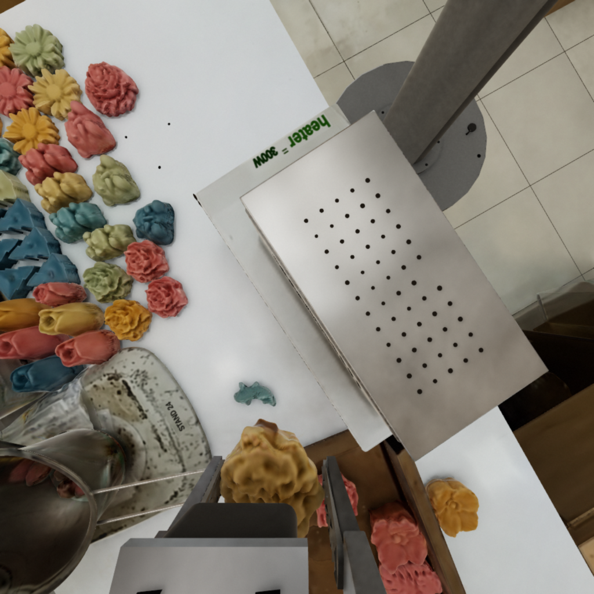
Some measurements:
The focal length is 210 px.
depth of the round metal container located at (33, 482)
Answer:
It's about 21 cm away.
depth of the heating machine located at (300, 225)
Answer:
It's about 11 cm away.
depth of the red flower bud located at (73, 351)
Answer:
It's about 22 cm away.
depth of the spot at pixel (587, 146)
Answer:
It's about 105 cm away.
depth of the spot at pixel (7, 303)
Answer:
It's about 23 cm away.
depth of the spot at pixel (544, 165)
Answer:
It's about 105 cm away.
